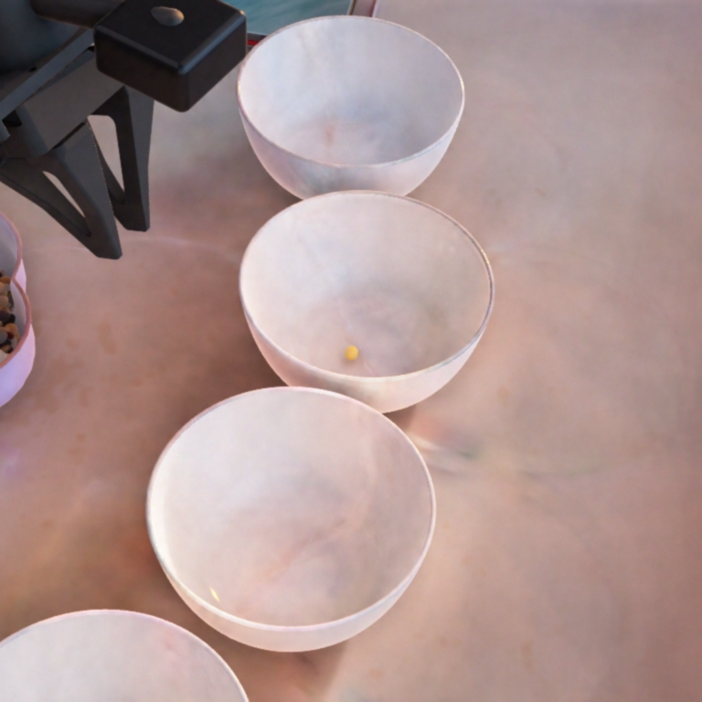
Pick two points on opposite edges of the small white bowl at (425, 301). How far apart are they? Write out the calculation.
Real size ≈ 11.8 cm
Edge pixels: (241, 259), (483, 331)
Apparent size = sqrt((483 - 241)^2 + (331 - 259)^2) = 252 px
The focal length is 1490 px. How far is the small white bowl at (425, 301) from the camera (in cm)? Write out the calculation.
Distance from the camera = focal length * real size / apparent size = 1490 * 11.8 / 252 = 69.8 cm
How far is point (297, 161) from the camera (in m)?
0.740
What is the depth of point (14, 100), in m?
0.563
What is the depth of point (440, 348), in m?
0.728
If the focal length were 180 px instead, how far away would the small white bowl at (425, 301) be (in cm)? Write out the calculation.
Distance from the camera = focal length * real size / apparent size = 180 * 11.8 / 252 = 8.4 cm
